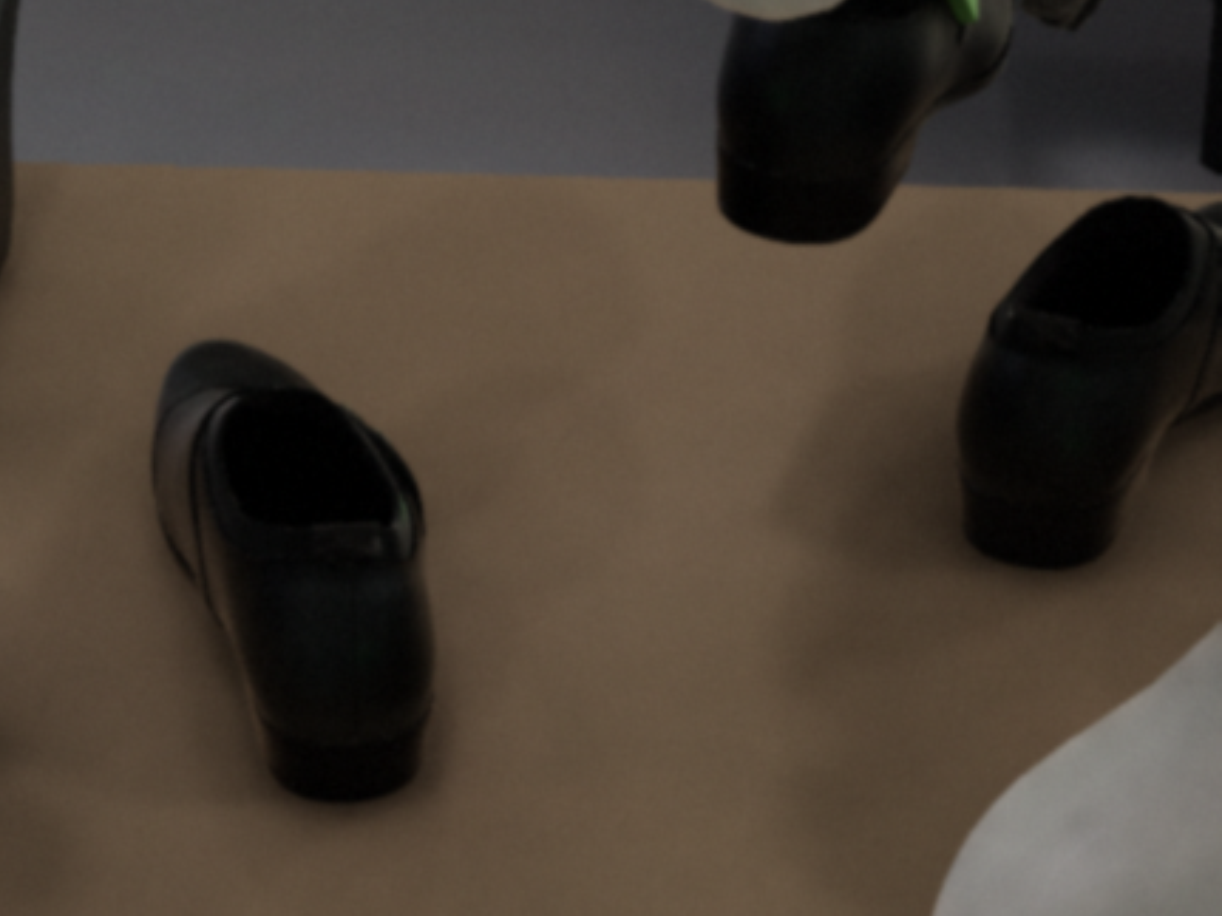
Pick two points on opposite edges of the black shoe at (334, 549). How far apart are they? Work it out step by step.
Actual size ≈ 8.6 cm
Opposite edges: (207, 607), (421, 510)
Size in the image = √((421 − 207)² + (607 − 510)²) = 235 px
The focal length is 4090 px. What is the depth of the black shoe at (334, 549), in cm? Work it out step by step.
Distance from the camera = focal length × actual size / size in the image = 4090 × 8.6 / 235 = 149.7 cm
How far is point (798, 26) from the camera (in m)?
1.452
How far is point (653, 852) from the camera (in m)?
1.417
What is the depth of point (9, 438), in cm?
165.4
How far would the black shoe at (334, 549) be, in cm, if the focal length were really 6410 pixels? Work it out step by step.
Distance from the camera = focal length × actual size / size in the image = 6410 × 8.6 / 235 = 234.6 cm
